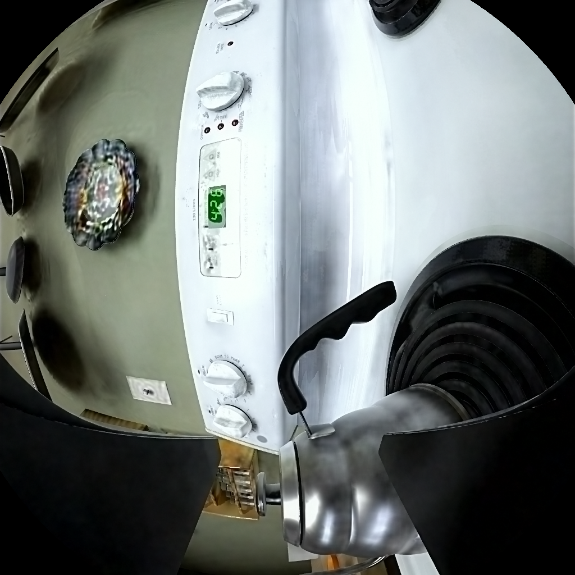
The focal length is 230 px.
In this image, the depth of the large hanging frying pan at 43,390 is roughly 27.9 cm.
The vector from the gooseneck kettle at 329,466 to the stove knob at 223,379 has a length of 18.4 cm.
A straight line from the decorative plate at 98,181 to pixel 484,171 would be 56.1 cm long.
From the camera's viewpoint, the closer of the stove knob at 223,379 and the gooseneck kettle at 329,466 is the gooseneck kettle.
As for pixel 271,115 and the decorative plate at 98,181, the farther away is the decorative plate at 98,181.
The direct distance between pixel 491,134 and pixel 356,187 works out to 18.1 cm.
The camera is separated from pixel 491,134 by 7.7 cm.
